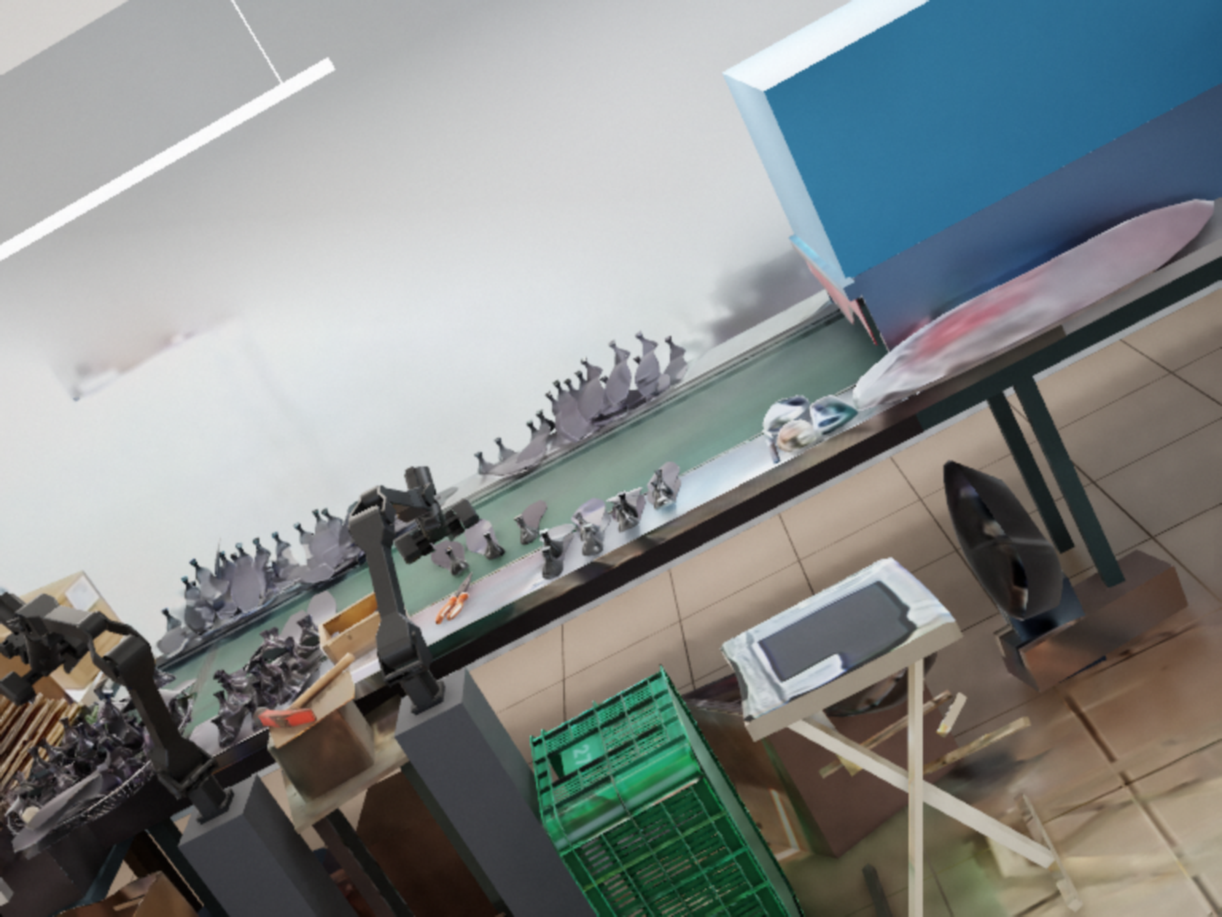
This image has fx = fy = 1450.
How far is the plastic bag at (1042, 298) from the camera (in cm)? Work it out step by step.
Physical span ≈ 76.4 cm
Edges: (853, 395), (1213, 211)
Span in the image = √((1213 − 853)² + (395 − 211)²) = 404 px
Distance from the camera = focal length × physical span / span in the image = 1450 × 76.4 / 404 = 274.2 cm
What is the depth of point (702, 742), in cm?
290.3
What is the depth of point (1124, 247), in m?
2.730
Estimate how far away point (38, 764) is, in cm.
290.4
